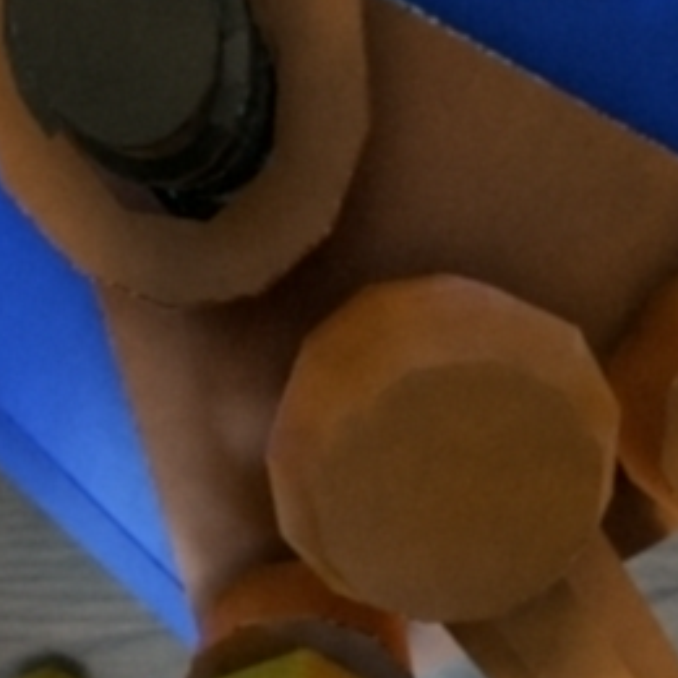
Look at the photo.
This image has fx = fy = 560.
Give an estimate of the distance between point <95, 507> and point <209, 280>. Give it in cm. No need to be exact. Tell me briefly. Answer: ~8 centimeters
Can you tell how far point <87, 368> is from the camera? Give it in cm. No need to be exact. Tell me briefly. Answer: Close to 12 centimeters.
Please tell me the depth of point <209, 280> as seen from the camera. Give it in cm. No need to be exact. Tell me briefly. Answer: Depth: 7 centimeters.
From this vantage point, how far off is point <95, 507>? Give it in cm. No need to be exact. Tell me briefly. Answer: 13 centimeters or so.
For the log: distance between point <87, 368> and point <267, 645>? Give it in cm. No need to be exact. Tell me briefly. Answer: About 7 centimeters.
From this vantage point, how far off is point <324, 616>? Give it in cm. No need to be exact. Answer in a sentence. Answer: Point <324, 616> sits about 8 centimeters away.
